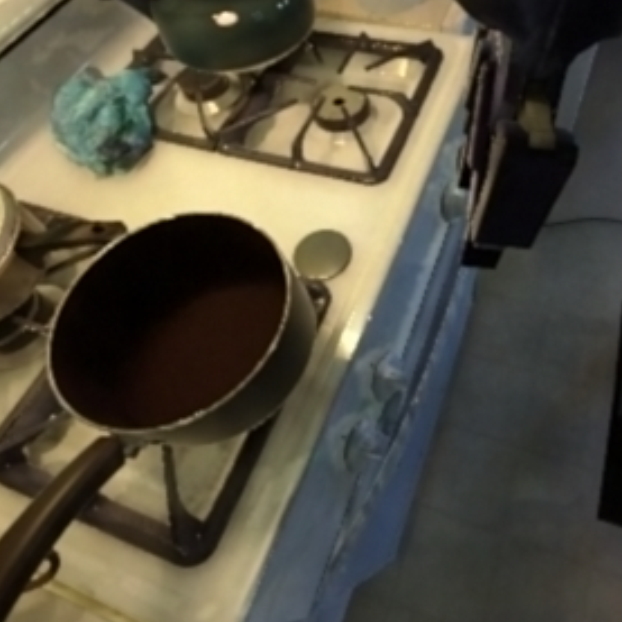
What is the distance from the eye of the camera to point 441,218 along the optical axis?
0.551 m

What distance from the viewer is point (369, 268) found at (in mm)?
457

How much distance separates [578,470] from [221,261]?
1.121 meters

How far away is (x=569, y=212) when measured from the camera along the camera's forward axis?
1.357 m

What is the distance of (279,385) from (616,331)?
4.162ft

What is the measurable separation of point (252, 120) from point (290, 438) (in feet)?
1.304

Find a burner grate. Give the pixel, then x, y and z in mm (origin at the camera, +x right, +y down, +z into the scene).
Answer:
(385, 169), at (104, -176, 501)

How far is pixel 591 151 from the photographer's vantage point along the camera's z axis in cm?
142.7

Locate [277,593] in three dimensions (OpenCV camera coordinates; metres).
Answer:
(-0.010, 0.229, 0.399)

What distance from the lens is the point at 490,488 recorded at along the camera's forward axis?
44.02 inches

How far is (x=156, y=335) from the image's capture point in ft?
1.551

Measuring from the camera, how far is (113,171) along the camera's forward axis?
2.121ft

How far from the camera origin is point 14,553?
29.9cm

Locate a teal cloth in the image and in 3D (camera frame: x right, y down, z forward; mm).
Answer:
(84, 133), at (-244, -225, 605)

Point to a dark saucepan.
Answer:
[160,369]

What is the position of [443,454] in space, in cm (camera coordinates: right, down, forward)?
(41.3, 39.2, 119.3)
